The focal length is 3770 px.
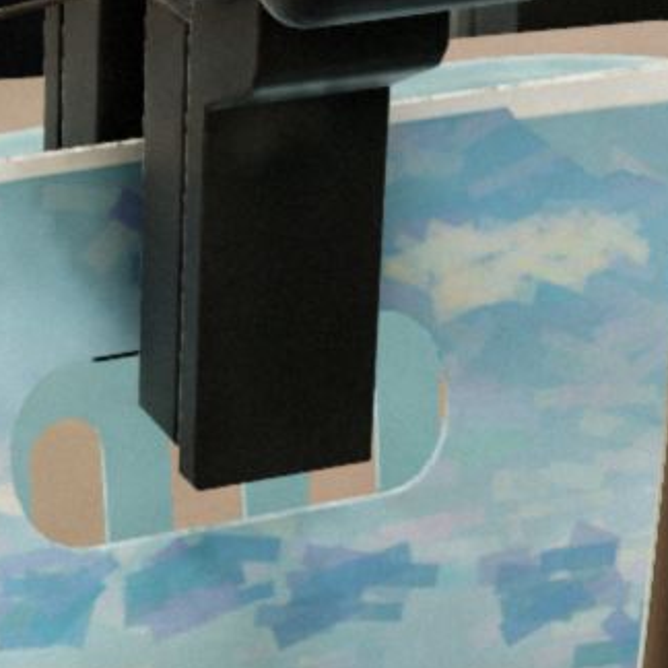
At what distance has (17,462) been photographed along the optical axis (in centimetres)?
46.4

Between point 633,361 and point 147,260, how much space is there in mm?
61

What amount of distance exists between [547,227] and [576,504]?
0.031m

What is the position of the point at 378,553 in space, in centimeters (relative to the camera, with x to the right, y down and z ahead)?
(0.5, 2.3, 40.1)

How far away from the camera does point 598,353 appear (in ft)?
1.335

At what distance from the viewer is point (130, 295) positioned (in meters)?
0.384

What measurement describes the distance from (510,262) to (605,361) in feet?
0.053

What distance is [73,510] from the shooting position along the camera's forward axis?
0.750 metres

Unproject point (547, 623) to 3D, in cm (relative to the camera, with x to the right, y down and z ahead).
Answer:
(2.3, 3.2, 41.2)

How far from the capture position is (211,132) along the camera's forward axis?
0.358 metres

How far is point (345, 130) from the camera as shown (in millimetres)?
364

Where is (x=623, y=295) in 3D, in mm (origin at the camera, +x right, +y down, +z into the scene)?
(31, -4, 407)

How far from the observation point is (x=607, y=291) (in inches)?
15.98

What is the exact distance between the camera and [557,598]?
41.1cm

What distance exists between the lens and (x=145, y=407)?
383 mm

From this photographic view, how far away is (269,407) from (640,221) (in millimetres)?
55
